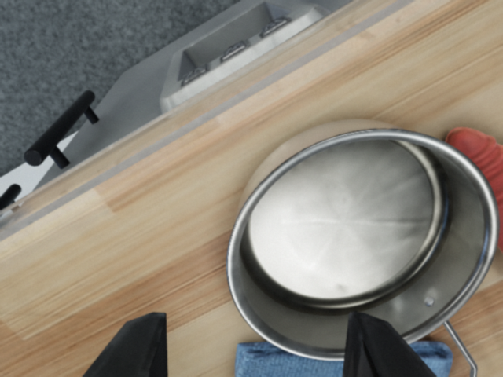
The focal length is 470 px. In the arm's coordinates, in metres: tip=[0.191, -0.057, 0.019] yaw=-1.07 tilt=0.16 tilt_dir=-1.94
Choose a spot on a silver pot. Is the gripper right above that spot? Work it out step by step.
Silver pot: at (401, 265)
Spot straight below the gripper: (238, 241)
Gap right in the image ≈ 0.071 m
Gap up in the image ≈ -0.017 m
Image right, in the arm's axes = (cos(yaw), sin(yaw)) = (cos(-1.07), sin(-1.07)) = (0.480, -0.877)
Image up, in the arm's axes = (-sin(yaw), cos(yaw)) = (0.877, 0.480)
Move = gap right × image right + gap up × image up = 0.071 × (0.480, -0.877) + (-0.017) × (0.877, 0.480) = (0.019, -0.070) m
Target = tip + move = (0.191, -0.057) + (0.019, -0.070) = (0.210, -0.127) m
Distance to move = √(0.019² + (-0.070)²) = 0.073 m
Lined up (within 0.02 m)? 0.073 ≥ 0.02, so no
